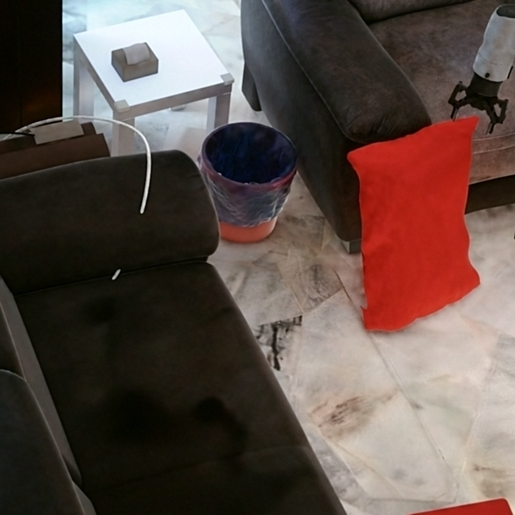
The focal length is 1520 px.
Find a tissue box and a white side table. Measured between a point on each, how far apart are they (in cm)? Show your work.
Tissue box: at (143, 61), depth ≈ 418.3 cm
White side table: at (189, 78), depth ≈ 423.9 cm
Gap across the image ≈ 12.7 cm
Depth gap = 423.9 − 418.3 = 5.6 cm
Distance = √(gap across the image² + depth gap²) = √(12.7² + 5.6²) = 13.9 cm
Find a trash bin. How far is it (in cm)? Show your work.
Location: (229, 156)
Edge pixels: (235, 122), (270, 233)
Size in the image = √((270 − 235)² + (233 − 122)²) = 116 px
Actual size ≈ 32.8 cm
Depth = focal length × actual size ÷ size in the image = 1520 × 32.8 ÷ 116 = 429.8 cm
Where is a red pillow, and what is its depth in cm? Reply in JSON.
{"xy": [434, 242], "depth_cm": 402.9}
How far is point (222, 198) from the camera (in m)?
4.155
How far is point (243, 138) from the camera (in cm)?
428.3
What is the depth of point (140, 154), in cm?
367.4
